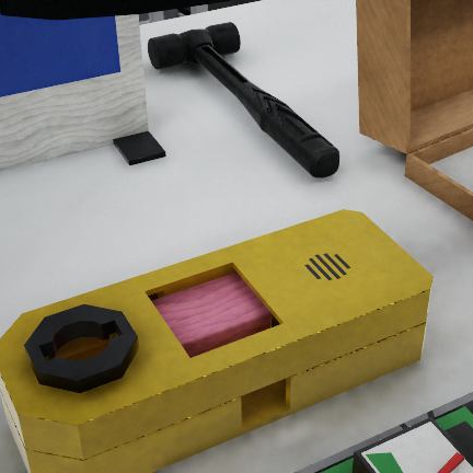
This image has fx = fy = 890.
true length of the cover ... 19.0 centimetres
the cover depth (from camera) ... 34.5 centimetres
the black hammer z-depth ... 54.6 centimetres
